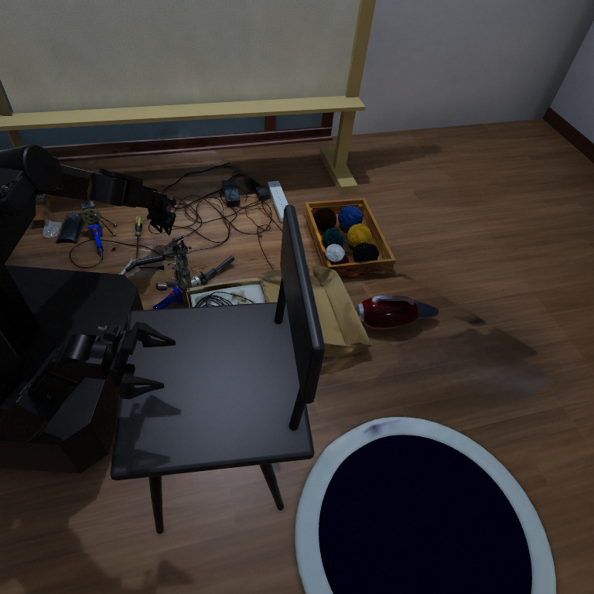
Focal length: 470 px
nearer the camera, the spot at (86, 524) or the red handheld vacuum cleaner seen at (398, 315)	spot at (86, 524)
distance from the tufting gun seen at (88, 211) to the white power strip seen at (274, 189) (feet)	3
viewer distance to the tufting gun seen at (88, 211) (feet)	6
farthest of the spot at (524, 504) and the chair seen at (267, 356)	spot at (524, 504)
